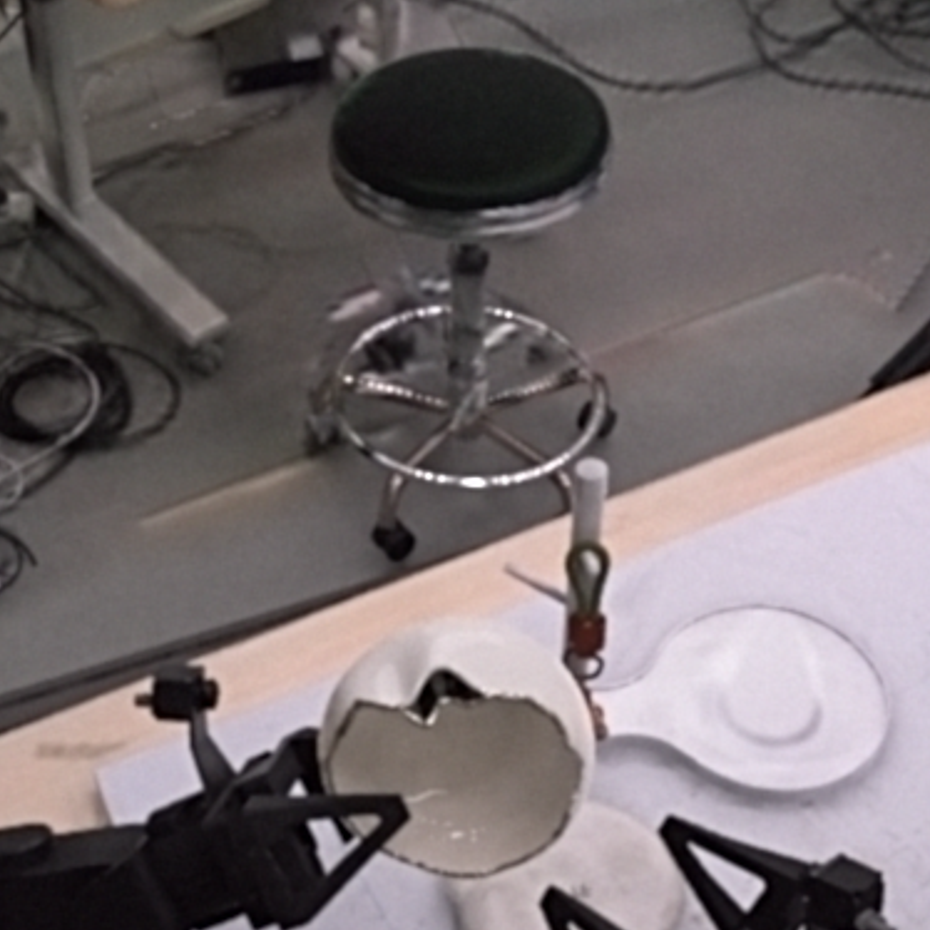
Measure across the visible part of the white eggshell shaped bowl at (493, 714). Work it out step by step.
Physical size: about 13.8 cm
Edges: (375, 644), (547, 849)
Size in pixels = sqrt((547 - 375)^2 + (849 - 644)^2) = 268 px
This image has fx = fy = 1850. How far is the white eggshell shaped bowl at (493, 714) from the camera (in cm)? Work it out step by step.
Distance from the camera = focal length * physical size / size in pixels = 1850 * 13.8 / 268 = 95.3 cm
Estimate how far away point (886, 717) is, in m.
1.30
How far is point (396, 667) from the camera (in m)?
0.92
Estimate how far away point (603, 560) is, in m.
1.17
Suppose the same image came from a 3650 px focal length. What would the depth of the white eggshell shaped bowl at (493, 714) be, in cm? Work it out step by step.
Distance from the camera = focal length * physical size / size in pixels = 3650 * 13.8 / 268 = 187.9 cm
